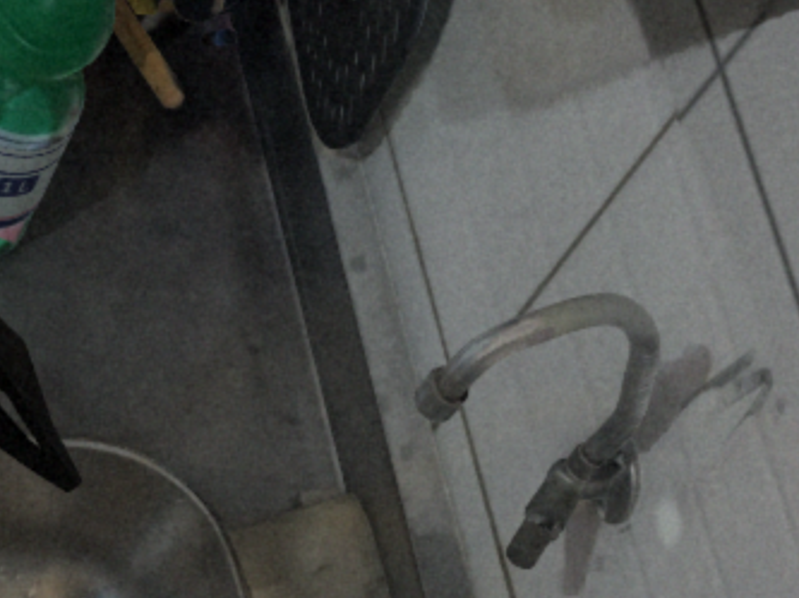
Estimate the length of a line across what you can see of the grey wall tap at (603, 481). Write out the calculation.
Real span ≈ 6.0 cm
Edges: (535, 492), (642, 476)
Apparent span = √((642 - 535)² + (492 - 476)²) = 108 px
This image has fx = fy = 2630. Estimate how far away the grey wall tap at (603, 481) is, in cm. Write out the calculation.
Depth = focal length · real span / apparent span = 2630 · 6.0 / 108 = 146.1 cm
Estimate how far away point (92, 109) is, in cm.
176.5
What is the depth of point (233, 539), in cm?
163.6
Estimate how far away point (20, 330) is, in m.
1.658
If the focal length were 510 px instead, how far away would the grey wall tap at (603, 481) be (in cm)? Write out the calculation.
Depth = focal length · real span / apparent span = 510 · 6.0 / 108 = 28.3 cm
